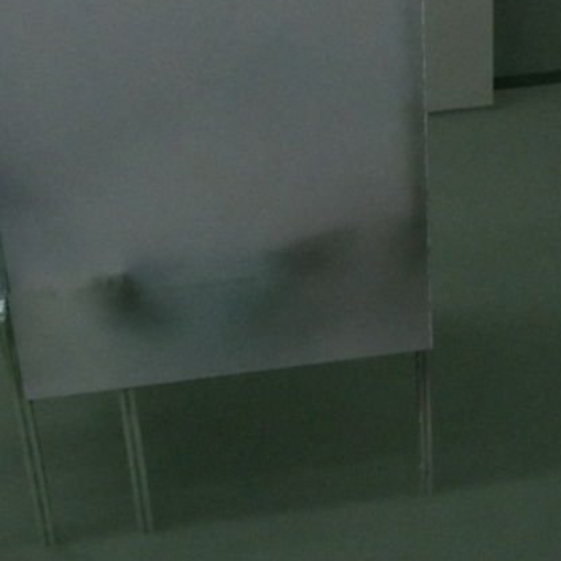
i need the depth for the spot at pixel (180, 330)
Give it in centimetres. Round it. Just the number.

282

How far from the camera would you say the spot at pixel (156, 284) is (centimetres)? Round it. Just the number.

276

What depth would a depth sensor at the camera report for the spot at pixel (284, 186) (centimetres)? Round it. Just the number.

270

